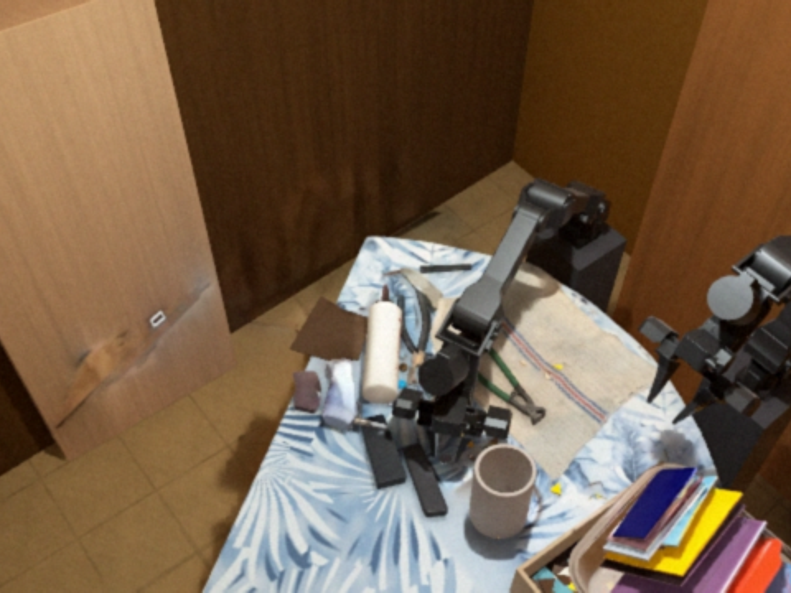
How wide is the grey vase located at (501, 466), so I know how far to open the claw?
Somewhere near 0.3 feet.
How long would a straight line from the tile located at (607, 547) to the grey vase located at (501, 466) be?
Roughly 0.7 feet in a straight line.
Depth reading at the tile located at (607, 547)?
Its depth is about 4.2 feet.
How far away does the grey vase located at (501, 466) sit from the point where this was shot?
I'd estimate 4.5 feet.
